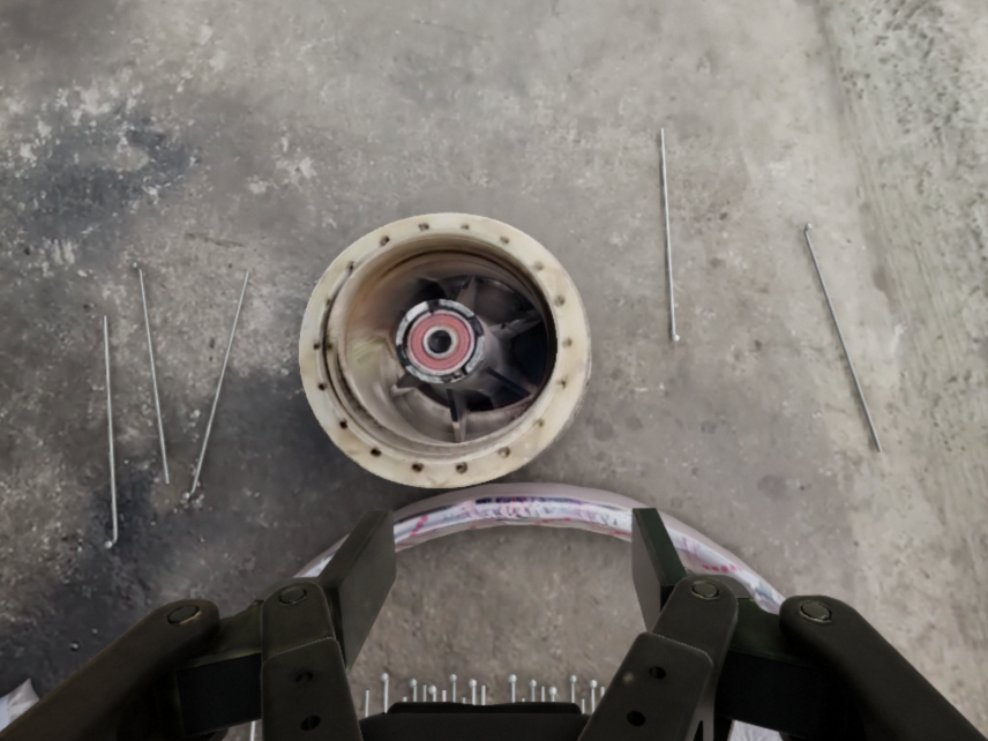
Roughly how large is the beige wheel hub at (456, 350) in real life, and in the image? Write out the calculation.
Real size ≈ 16.4 cm
Opposite edges: (297, 350), (590, 350)
Size in the image = 590 - 297 = 293 px
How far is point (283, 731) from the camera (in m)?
0.070
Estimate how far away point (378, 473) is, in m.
0.290
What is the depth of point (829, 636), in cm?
9.0
